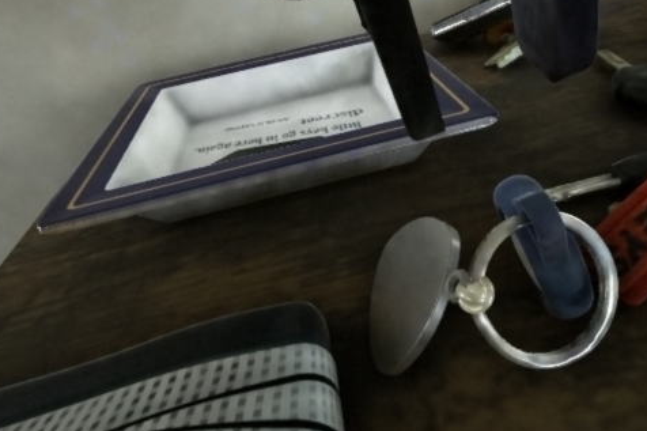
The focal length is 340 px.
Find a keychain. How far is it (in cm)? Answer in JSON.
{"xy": [397, 321], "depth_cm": 8.1}
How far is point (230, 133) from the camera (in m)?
0.191
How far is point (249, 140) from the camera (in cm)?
18.1
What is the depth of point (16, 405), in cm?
7.6
